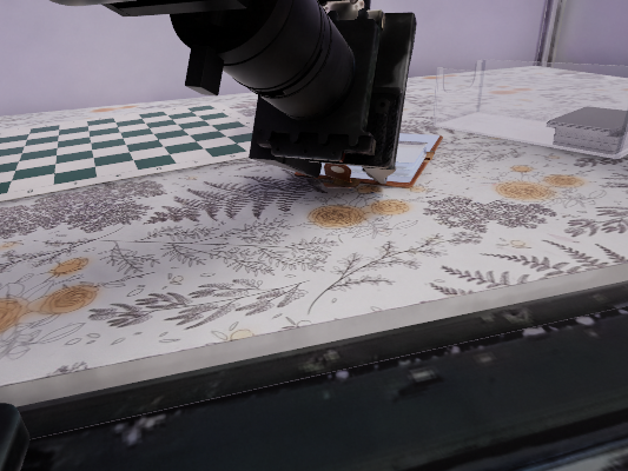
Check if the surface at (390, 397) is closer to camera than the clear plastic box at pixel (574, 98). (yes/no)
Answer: Yes.
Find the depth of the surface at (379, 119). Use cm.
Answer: About 28.6 cm.
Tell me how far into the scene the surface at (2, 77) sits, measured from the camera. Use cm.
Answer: About 72.6 cm.
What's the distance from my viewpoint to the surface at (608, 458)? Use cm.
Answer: About 14.1 cm.
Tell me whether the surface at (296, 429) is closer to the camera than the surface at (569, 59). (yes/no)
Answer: Yes.
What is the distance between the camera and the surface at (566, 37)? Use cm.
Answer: About 93.4 cm.
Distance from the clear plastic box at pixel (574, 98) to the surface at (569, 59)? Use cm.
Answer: About 63.9 cm.
